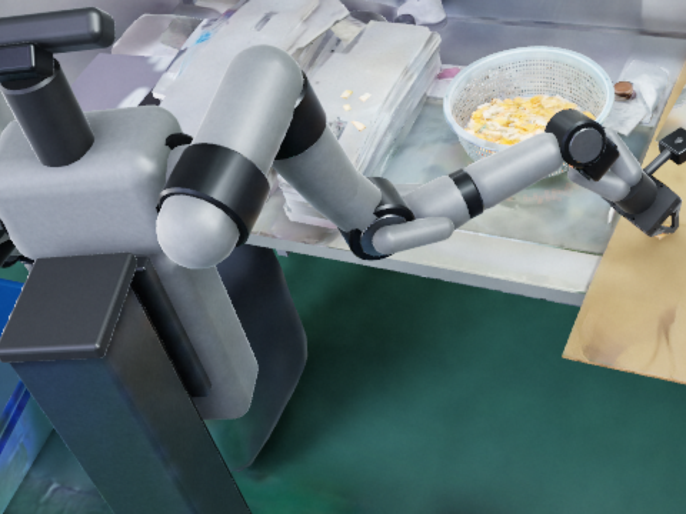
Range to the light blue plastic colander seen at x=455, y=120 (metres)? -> 1.73 metres
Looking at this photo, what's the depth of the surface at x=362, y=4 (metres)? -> 2.06 metres
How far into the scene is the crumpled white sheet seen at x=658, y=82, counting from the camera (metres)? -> 1.77 metres
